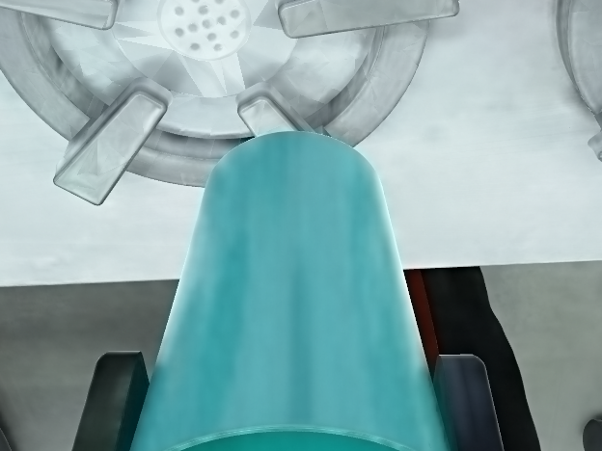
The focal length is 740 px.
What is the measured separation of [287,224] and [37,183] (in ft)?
0.575

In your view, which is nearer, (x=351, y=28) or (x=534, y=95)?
(x=351, y=28)

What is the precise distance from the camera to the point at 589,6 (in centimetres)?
20.4

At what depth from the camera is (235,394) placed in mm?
96

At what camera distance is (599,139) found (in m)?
0.226

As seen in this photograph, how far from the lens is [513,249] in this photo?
0.960 feet

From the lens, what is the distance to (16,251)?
0.965 feet

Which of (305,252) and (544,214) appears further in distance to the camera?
(544,214)

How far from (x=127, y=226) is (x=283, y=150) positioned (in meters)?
0.160

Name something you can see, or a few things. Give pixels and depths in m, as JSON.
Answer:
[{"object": "teal cup", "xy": [344, 432], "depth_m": 0.092}]

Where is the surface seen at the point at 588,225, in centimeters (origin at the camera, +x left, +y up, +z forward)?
(-11.1, 0.0, 28.3)

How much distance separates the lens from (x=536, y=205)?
0.904 ft

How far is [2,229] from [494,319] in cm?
61.5

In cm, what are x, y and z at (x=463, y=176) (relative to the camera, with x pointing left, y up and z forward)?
(-5.9, 1.8, 26.5)

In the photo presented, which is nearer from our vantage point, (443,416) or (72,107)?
(443,416)

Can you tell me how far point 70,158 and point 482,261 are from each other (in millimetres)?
164

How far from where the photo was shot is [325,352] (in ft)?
0.329

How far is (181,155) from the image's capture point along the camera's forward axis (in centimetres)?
24.4
